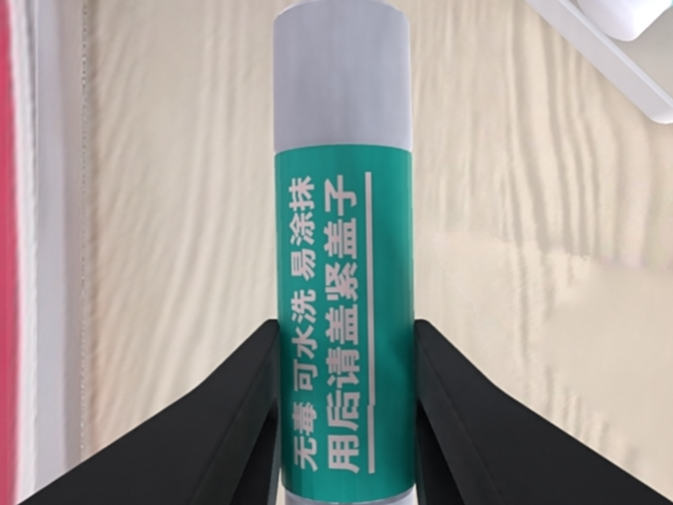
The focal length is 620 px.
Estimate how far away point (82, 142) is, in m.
0.21
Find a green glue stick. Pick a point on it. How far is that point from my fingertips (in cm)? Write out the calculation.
Where the fingertips would meet: pixel (346, 345), depth ≈ 11.8 cm
Green glue stick: pixel (332, 198), depth ≈ 10.1 cm
Ahead = object depth - fingertip depth = 10.1 - 11.8 = -1.7 cm
Right of the fingertips ≈ -0.2 cm
Down from the fingertips ≈ -2.6 cm
Straight-line distance = √(ahead² + right² + down²) = √((-1.7)² + (-0.2)² + (-2.6)²) = 3.1 cm
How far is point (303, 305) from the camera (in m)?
0.10
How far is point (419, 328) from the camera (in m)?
0.11
